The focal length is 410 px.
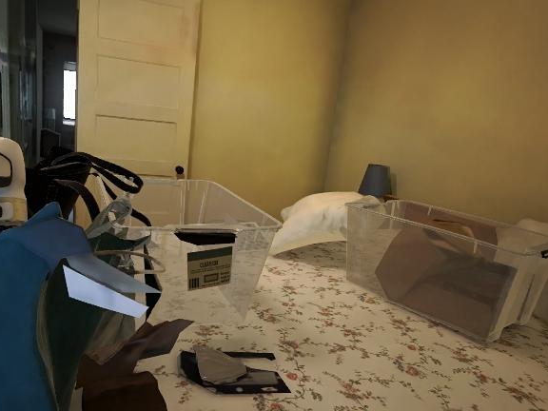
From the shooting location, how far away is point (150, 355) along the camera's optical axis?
0.543 m

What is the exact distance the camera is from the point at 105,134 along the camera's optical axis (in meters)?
2.531

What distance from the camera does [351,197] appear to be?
1.659 m

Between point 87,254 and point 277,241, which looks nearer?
point 87,254

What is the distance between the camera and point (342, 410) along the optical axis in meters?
0.757

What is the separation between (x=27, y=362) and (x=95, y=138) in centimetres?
237.0

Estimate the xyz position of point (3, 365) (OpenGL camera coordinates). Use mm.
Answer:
(-256, -152, -376)

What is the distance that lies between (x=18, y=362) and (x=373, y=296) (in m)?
1.073

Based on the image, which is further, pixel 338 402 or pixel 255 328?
pixel 255 328

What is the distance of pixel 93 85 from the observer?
7.988 ft

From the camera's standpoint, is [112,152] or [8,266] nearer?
[8,266]

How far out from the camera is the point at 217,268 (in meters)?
0.940

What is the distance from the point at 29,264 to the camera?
1.301ft

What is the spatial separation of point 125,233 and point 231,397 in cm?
35.8

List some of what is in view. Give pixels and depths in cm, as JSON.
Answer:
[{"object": "opened packaging", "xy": [210, 364], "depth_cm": 80.2}, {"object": "clear container", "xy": [471, 295], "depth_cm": 106.9}]

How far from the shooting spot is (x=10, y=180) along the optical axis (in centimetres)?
77.8

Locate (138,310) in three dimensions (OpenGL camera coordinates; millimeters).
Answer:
(-136, -106, -405)

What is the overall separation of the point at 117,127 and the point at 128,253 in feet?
7.369
